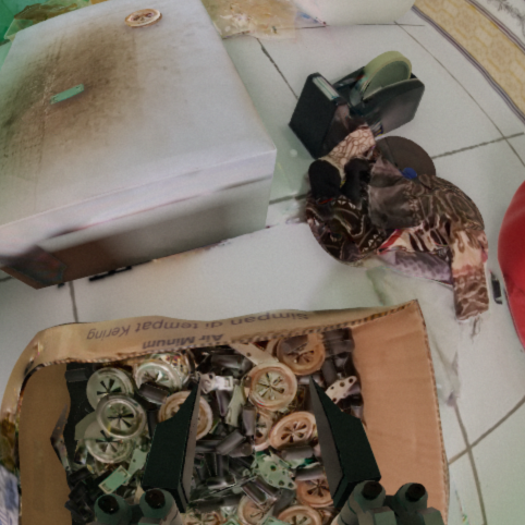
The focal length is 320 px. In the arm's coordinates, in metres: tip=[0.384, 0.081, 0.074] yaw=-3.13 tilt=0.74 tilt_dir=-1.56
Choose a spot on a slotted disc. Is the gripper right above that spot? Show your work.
Slotted disc: pixel (256, 371)
Where the gripper would land: (249, 377)
Offset right in the image ≈ 0.005 m
Offset up in the image ≈ 0.004 m
Image right, in the arm's axes = (cos(yaw), sin(yaw)) = (cos(-3.13), sin(-3.13)) = (-1.000, -0.012)
Image up, in the arm's axes = (-sin(yaw), cos(yaw)) = (0.012, -1.000)
Move = offset right · image right + offset up · image up = 0.005 · (-1.000, -0.012) + 0.004 · (0.012, -1.000) = (-0.005, -0.004) m
Target = tip + move = (0.384, 0.081) + (-0.005, -0.004) = (0.379, 0.077) m
Distance to move = √((-0.005)² + (-0.004)²) = 0.006 m
Lined up (within 0.02 m)? 0.006 < 0.02, so yes
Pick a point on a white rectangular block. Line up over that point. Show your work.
White rectangular block: pixel (183, 122)
Where the gripper would land: (249, 377)
Offset right in the image ≈ -0.043 m
Offset up in the image ≈ 0.158 m
Image right, in the arm's axes = (cos(yaw), sin(yaw)) = (cos(-3.13), sin(-3.13)) = (-1.000, -0.012)
Image up, in the arm's axes = (-sin(yaw), cos(yaw)) = (0.012, -1.000)
Move = offset right · image right + offset up · image up = -0.043 · (-1.000, -0.012) + 0.158 · (0.012, -1.000) = (0.045, -0.157) m
Target = tip + move = (0.384, 0.081) + (0.045, -0.157) = (0.429, -0.076) m
Distance to move = √(0.045² + (-0.157)²) = 0.163 m
Lined up before the move (within 0.02 m)? 0.163 ≥ 0.02, so no
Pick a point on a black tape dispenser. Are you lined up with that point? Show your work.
Black tape dispenser: pixel (394, 108)
Where the gripper would land: (249, 377)
Offset right in the image ≈ 0.169 m
Offset up in the image ≈ 0.260 m
Image right, in the arm's axes = (cos(yaw), sin(yaw)) = (cos(-3.13), sin(-3.13)) = (-1.000, -0.012)
Image up, in the arm's axes = (-sin(yaw), cos(yaw)) = (0.012, -1.000)
Move = offset right · image right + offset up · image up = 0.169 · (-1.000, -0.012) + 0.260 · (0.012, -1.000) = (-0.166, -0.262) m
Target = tip + move = (0.384, 0.081) + (-0.166, -0.262) = (0.218, -0.181) m
Distance to move = √((-0.166)² + (-0.262)²) = 0.310 m
Lined up (within 0.02 m)? 0.310 ≥ 0.02, so no
